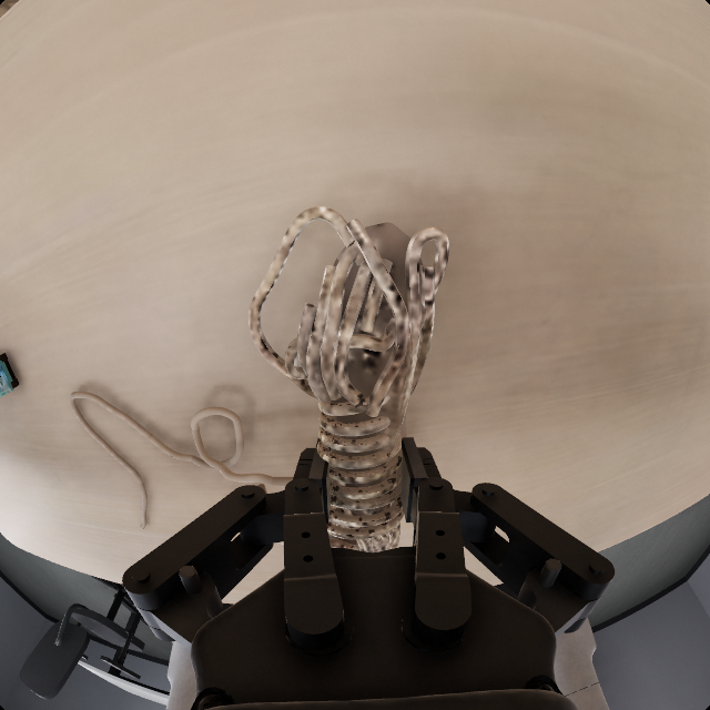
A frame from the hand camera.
The spot at (4, 358) and the spot at (182, 316): distance? Answer in cm. A rough figure will do. Tell me briefly.
21 cm
Say which is nearer to the lens: the spot at (182, 316) or the spot at (233, 450). Tell me briefly.
The spot at (182, 316), by the look of it.
Need depth of the spot at (259, 546) from the camera. Answer in cm. A rough figure will do. Tell me briefly.
Roughly 11 cm.
quick q: the spot at (4, 358) under 12 cm from the cam? Yes or no?
no
